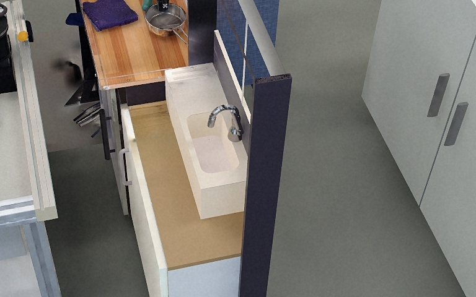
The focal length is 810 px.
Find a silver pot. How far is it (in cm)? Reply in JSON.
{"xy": [154, 18], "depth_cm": 194.0}
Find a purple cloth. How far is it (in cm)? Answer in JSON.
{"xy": [106, 12], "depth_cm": 193.8}
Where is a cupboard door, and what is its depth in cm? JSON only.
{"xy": [158, 283], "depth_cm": 164.3}
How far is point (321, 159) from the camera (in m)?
2.366
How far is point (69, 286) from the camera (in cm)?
204.8
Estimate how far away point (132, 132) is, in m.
1.807
